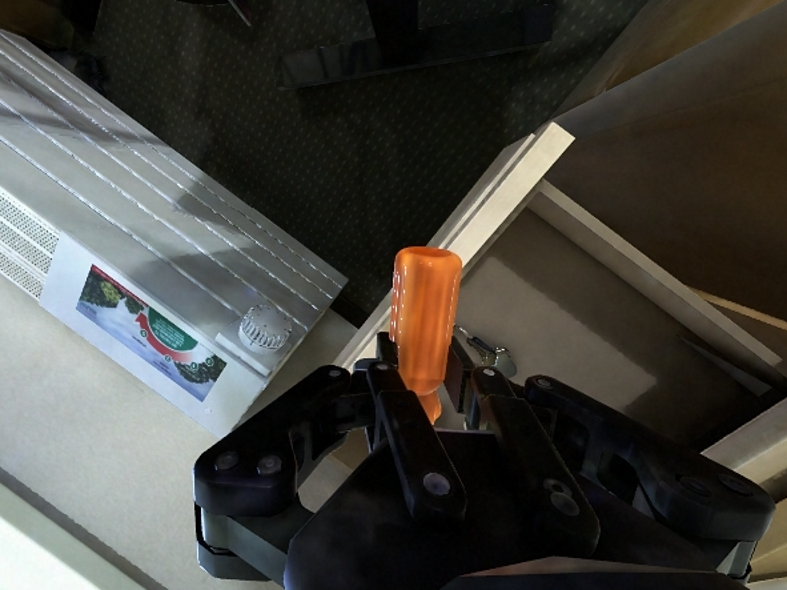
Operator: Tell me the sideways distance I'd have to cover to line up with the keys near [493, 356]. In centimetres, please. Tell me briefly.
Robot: Approximately 12.1 cm to the right.
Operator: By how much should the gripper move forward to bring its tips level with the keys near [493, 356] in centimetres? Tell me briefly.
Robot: 18.2 cm or so.
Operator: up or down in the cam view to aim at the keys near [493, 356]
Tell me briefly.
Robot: Go down.
